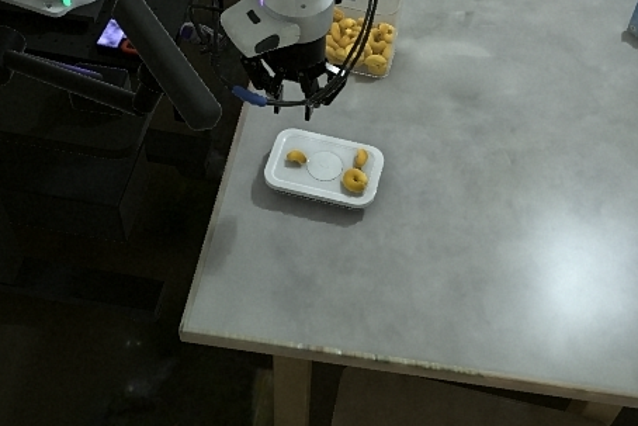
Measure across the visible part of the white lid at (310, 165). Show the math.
True size: about 16.1 cm
Edge pixels: (270, 156), (379, 181)
Size in pixels = sqrt((379 - 270)^2 + (181 - 156)^2) = 112 px
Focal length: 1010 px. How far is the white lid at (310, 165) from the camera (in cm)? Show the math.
Distance = focal length * true size / size in pixels = 1010 * 16.1 / 112 = 145.2 cm
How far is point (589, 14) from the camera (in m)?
1.74
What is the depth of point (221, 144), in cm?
241.5
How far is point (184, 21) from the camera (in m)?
1.65
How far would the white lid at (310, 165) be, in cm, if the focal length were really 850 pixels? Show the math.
Distance = focal length * true size / size in pixels = 850 * 16.1 / 112 = 122.2 cm
